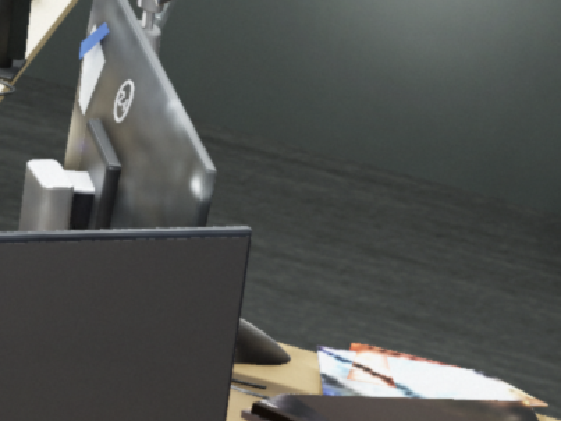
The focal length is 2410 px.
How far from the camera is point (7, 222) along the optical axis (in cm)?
480.5

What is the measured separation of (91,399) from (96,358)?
0.144 feet

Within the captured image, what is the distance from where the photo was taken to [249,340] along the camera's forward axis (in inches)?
117.42

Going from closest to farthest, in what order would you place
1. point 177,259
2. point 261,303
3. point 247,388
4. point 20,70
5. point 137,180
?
1. point 177,259
2. point 137,180
3. point 247,388
4. point 20,70
5. point 261,303

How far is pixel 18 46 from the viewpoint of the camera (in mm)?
3476

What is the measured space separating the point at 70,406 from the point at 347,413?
1.959ft

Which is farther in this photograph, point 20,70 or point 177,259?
point 20,70

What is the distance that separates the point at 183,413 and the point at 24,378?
0.562 ft

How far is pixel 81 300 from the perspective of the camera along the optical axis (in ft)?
7.482

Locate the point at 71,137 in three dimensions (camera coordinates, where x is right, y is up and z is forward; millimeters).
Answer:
(-239, 84, 2772)

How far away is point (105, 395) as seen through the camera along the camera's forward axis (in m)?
2.333

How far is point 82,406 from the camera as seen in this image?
2330mm

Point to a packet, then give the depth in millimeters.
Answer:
(372, 368), 2997 millimeters

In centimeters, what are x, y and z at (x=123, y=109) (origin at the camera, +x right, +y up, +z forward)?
(-16.5, 10.6, 254.0)

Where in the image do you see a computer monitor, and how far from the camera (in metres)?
(124, 184), 2.501 metres

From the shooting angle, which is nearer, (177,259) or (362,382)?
(177,259)

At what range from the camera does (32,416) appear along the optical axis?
7.598ft

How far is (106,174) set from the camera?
251.8cm

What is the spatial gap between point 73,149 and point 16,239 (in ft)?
1.717
